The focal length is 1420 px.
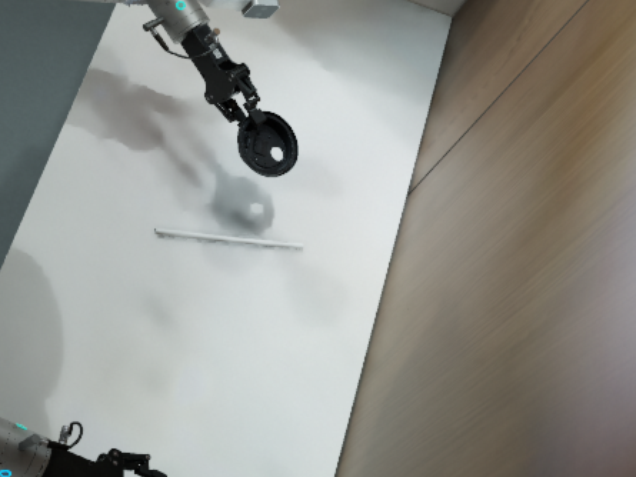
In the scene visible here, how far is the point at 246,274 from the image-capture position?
6.374 ft

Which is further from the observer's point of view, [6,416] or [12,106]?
[12,106]

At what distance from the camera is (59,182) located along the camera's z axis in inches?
74.59

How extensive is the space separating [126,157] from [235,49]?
0.271 meters

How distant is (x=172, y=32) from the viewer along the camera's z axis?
6.065 ft

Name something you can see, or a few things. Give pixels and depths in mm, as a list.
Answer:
- white straw (182, 233): 1925 mm
- black cup lid (260, 163): 1868 mm

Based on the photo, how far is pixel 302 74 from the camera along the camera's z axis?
2137mm

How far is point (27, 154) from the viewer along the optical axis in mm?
2656

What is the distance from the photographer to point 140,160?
1959 millimetres

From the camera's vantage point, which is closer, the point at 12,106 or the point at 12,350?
the point at 12,350

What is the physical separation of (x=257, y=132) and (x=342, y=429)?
0.411 metres

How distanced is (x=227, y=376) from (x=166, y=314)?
115 mm

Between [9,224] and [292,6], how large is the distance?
0.731 m

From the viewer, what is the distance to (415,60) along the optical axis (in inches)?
88.08

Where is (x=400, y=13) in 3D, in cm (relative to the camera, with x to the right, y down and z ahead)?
(13.2, -35.9, 227.0)

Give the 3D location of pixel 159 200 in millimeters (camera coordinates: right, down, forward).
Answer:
(-217, -52, 1942)

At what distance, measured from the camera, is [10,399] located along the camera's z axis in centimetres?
173.4

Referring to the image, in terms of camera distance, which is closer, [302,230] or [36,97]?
[302,230]
